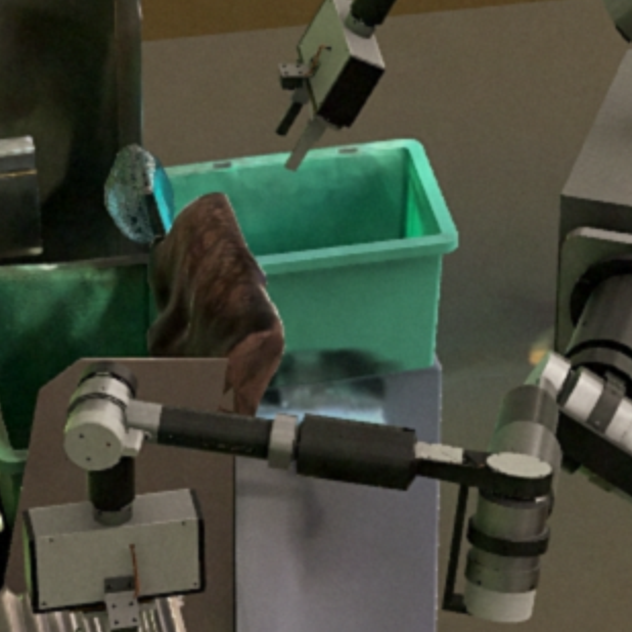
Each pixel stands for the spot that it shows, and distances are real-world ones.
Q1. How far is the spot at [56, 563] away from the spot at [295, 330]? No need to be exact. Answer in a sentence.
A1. The distance of the spot at [56, 563] from the spot at [295, 330] is about 1.1 m.

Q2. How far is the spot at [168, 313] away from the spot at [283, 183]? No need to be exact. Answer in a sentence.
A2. The distance of the spot at [168, 313] from the spot at [283, 183] is about 0.7 m.

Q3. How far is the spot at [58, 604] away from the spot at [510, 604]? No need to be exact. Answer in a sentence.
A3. The distance of the spot at [58, 604] from the spot at [510, 604] is about 0.4 m.

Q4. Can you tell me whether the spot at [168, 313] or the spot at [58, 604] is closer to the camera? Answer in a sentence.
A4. In the depth comparison of the spot at [168, 313] and the spot at [58, 604], the closer one is the spot at [58, 604].

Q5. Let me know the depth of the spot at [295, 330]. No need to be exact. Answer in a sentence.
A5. The spot at [295, 330] lies at roughly 4.3 m from the camera.

